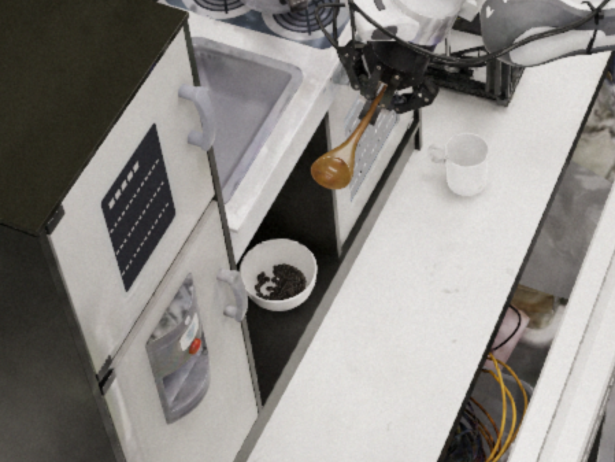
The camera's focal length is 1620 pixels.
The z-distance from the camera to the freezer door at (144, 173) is 1.7 m.
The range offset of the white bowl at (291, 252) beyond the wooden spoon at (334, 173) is 0.5 m.
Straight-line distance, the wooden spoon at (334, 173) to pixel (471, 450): 0.8 m.
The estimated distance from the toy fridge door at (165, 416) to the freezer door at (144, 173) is 0.4 m.
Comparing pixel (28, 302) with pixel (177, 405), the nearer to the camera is pixel (28, 302).
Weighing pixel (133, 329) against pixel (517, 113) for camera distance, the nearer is pixel (133, 329).
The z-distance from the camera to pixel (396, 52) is 1.9 m.
